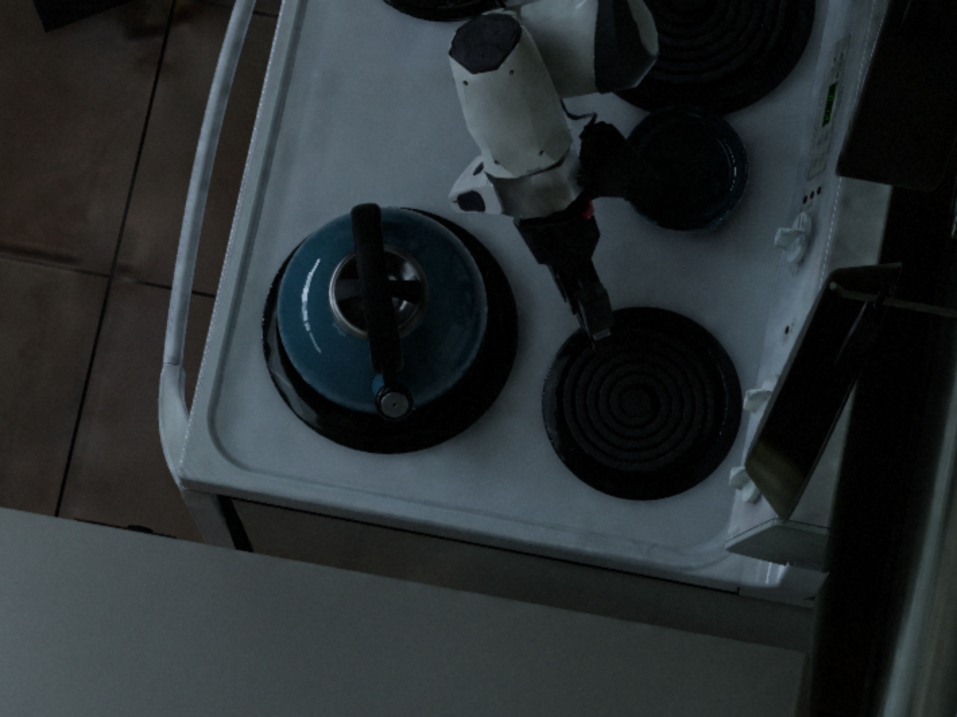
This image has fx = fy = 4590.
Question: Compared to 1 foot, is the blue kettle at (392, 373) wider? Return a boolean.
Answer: False

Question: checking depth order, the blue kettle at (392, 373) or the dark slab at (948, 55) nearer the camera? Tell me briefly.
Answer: The dark slab, I think.

